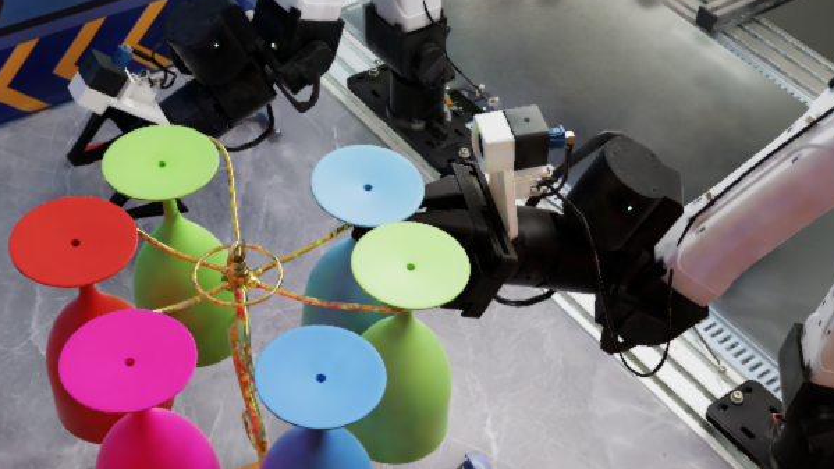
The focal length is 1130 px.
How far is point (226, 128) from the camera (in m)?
1.11
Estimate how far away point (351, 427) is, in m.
0.80
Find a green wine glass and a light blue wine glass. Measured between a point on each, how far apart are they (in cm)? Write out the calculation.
Green wine glass: at (141, 173), depth ≈ 74.0 cm
Light blue wine glass: at (344, 176), depth ≈ 75.1 cm
Difference in the image plane ≈ 13.1 cm
Depth difference = 75.1 − 74.0 = 1.1 cm
Straight-line distance = √(difference in the image plane² + depth difference²) = √(13.1² + 1.1²) = 13.1 cm
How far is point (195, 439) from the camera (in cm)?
70.8
